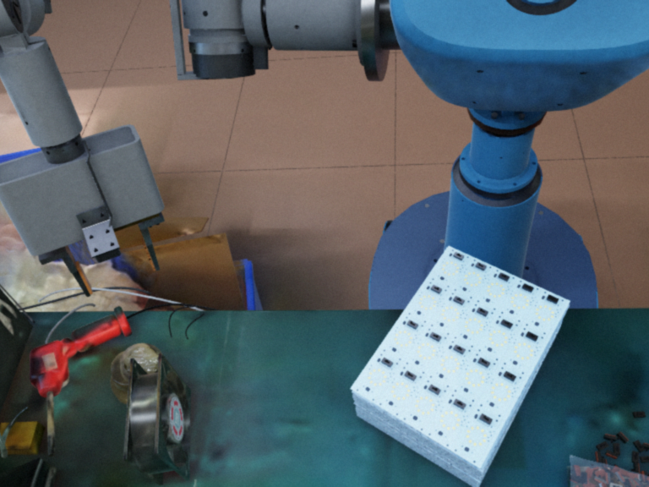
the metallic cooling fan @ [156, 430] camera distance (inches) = 26.2
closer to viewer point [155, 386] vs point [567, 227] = point [155, 386]
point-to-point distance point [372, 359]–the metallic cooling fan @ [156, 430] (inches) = 10.3
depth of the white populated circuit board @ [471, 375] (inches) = 27.4
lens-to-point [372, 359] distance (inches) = 28.4
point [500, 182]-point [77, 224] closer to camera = point [77, 224]
